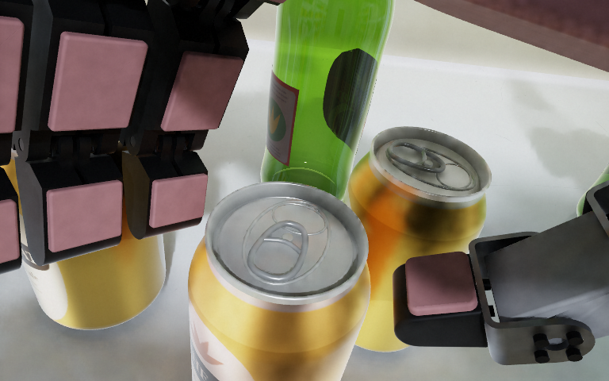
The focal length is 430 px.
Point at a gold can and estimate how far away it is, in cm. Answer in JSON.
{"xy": [282, 302], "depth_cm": 12.2}
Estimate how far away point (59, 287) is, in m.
0.196
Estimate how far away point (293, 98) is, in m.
0.263
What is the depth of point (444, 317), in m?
0.129
